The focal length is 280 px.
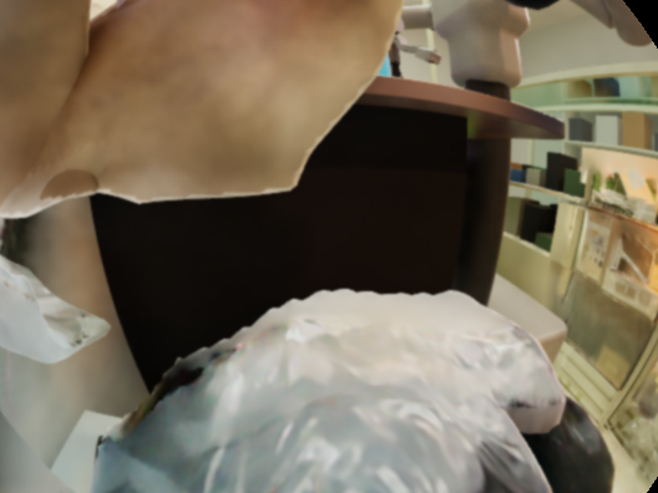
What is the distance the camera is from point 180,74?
74 mm

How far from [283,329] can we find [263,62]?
145 mm

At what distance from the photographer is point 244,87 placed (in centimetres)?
8.0

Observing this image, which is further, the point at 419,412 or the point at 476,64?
the point at 476,64

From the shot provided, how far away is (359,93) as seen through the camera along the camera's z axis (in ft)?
0.327

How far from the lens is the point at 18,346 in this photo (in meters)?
0.077

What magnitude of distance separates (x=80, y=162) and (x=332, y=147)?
0.213m

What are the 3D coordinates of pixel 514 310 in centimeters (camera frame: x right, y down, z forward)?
(57.1, 18.5, 73.0)

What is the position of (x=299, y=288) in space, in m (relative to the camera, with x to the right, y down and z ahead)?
(-0.031, 0.044, 0.299)

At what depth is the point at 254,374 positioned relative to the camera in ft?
0.491

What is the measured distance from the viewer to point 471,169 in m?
0.653

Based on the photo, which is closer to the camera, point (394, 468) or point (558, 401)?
point (394, 468)

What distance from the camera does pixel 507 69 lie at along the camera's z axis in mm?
506

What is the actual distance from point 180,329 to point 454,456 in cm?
31.0

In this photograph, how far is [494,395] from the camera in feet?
0.470

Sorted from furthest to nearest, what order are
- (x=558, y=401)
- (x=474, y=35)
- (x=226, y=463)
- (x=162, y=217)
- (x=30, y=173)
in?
(x=474, y=35), (x=162, y=217), (x=558, y=401), (x=226, y=463), (x=30, y=173)

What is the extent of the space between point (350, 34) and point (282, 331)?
158mm
